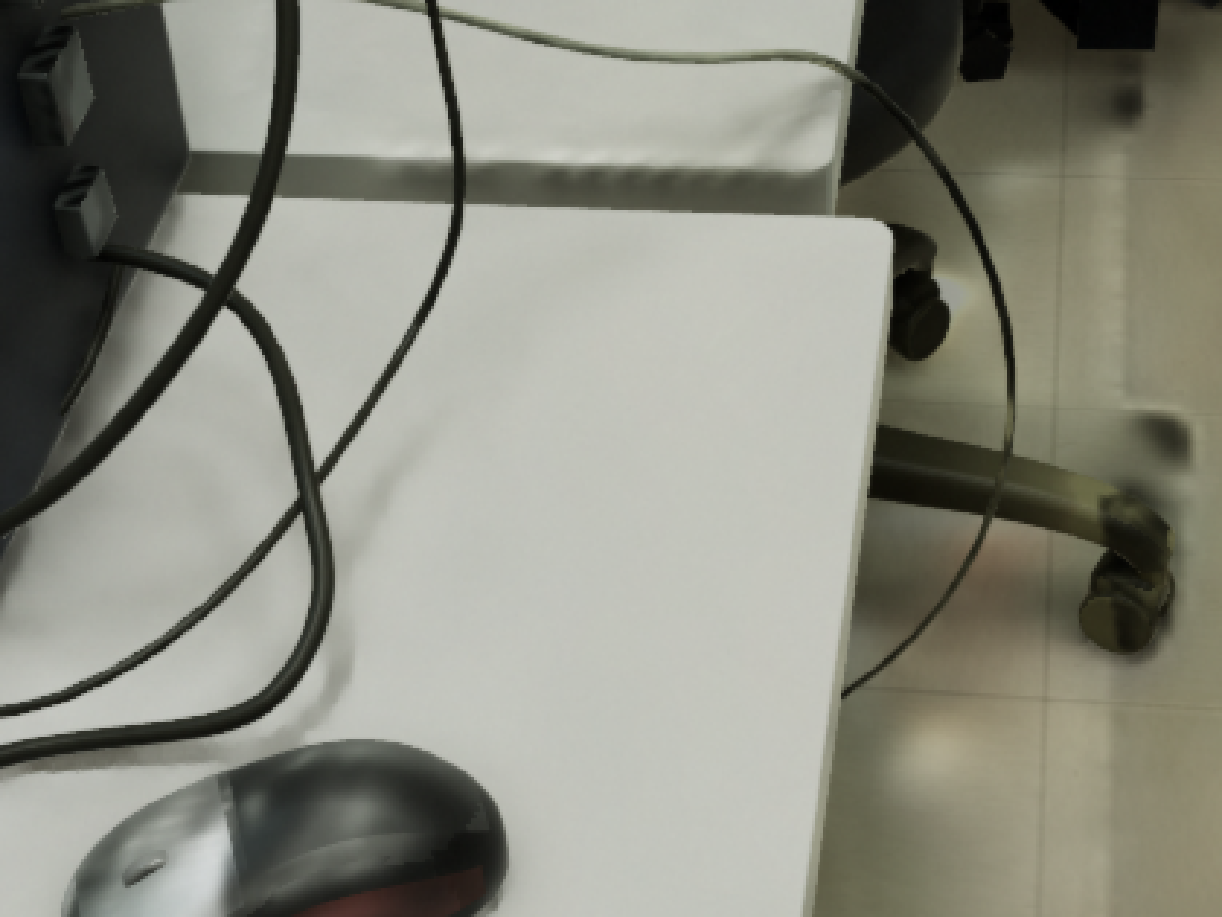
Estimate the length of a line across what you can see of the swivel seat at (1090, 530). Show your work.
True size ≈ 13.8 cm
Endpoints: (1036, 459), (1160, 622)
Size in the image = √((1160 − 1036)² + (622 − 459)²) = 205 px
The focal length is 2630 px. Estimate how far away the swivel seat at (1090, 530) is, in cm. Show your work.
Distance = focal length × true size ÷ size in the image = 2630 × 13.8 ÷ 205 = 177.0 cm
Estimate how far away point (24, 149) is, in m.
0.80
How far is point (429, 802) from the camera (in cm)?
67.9
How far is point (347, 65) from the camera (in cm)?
100.7
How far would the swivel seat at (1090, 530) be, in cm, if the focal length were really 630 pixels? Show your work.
Distance = focal length × true size ÷ size in the image = 630 × 13.8 ÷ 205 = 42.4 cm
